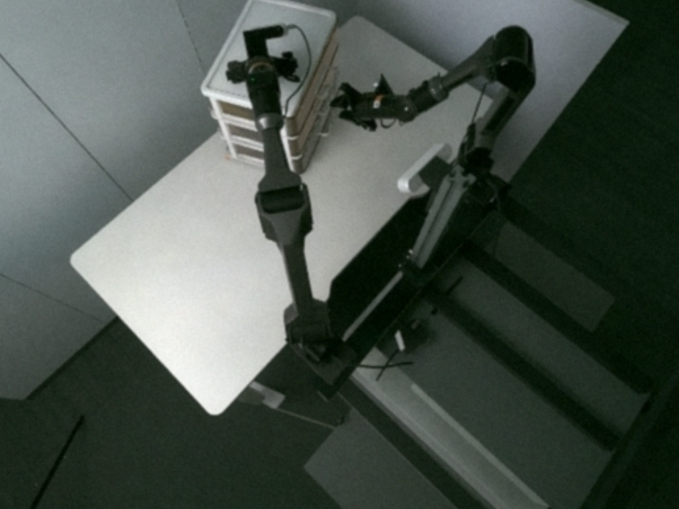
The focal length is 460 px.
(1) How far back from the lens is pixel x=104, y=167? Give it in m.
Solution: 1.29 meters
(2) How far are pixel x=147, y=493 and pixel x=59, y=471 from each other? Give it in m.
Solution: 0.35 meters
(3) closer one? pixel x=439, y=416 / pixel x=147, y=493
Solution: Pixel x=439, y=416
